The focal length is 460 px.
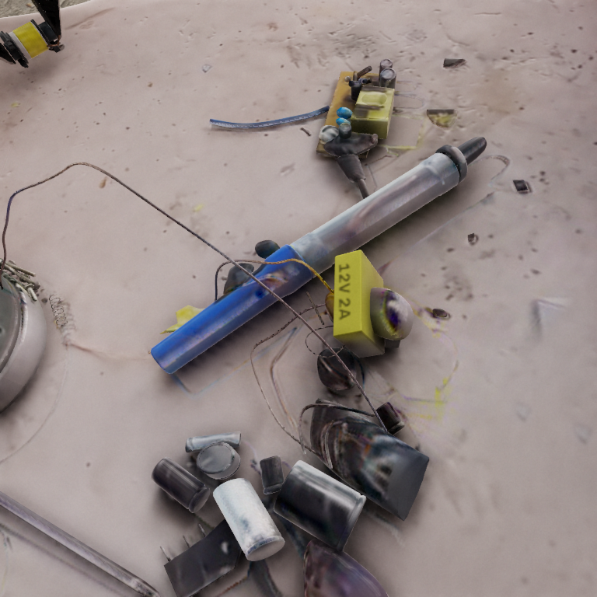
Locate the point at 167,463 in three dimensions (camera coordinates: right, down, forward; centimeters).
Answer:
(-4.9, 6.2, 17.2)

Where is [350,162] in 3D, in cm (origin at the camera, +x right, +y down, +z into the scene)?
(2.5, -6.7, 22.7)

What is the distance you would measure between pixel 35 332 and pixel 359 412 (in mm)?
143

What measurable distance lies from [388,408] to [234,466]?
0.201 feet

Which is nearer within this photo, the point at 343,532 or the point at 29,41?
the point at 343,532

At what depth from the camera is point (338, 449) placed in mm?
164

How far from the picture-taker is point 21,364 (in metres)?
0.19

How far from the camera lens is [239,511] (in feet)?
0.51

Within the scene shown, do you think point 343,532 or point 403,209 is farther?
point 403,209

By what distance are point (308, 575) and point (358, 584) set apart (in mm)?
16

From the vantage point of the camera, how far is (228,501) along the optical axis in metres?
0.16

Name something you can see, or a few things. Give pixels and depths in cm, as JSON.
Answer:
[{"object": "small yellow coil", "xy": [33, 35], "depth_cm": 27.7}, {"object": "small circuit board", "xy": [371, 92], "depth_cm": 23.3}, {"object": "silvery capacitor", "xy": [248, 520], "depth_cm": 15.5}, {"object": "dark electronic component", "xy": [356, 458], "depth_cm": 16.2}, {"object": "yellow transformer", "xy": [378, 313], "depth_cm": 17.4}, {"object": "blue wire", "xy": [232, 124], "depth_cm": 25.3}]

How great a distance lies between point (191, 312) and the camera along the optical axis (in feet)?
0.66

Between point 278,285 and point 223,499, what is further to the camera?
point 278,285

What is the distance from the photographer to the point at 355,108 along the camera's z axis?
23.0 cm

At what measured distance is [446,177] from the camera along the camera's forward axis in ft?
0.68

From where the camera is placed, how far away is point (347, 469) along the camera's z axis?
16.1 centimetres

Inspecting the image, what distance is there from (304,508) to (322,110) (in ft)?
0.65
